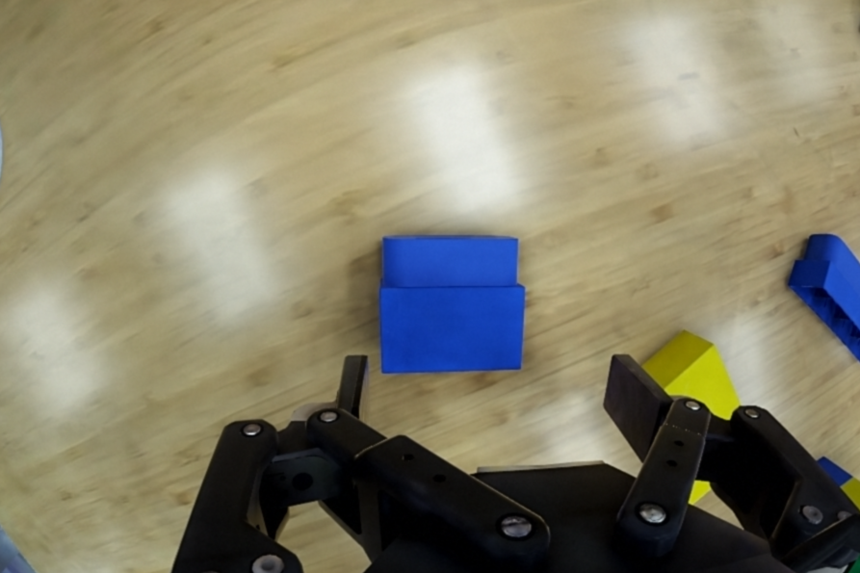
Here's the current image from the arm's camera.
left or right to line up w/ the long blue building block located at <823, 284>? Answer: Relative to my fingers, the long blue building block located at <823, 284> is on my right.
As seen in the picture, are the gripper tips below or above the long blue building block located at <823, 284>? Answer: The gripper tips appear below the long blue building block located at <823, 284> in the picture.
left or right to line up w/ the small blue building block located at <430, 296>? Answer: Relative to my fingers, the small blue building block located at <430, 296> is on my left.
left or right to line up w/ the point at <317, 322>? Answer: Relative to my fingers, the point at <317, 322> is on my left.
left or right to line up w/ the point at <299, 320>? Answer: Relative to my fingers, the point at <299, 320> is on my left.
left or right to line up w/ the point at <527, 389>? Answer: Relative to my fingers, the point at <527, 389> is on my right.
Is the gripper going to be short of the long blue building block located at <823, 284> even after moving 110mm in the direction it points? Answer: Nope
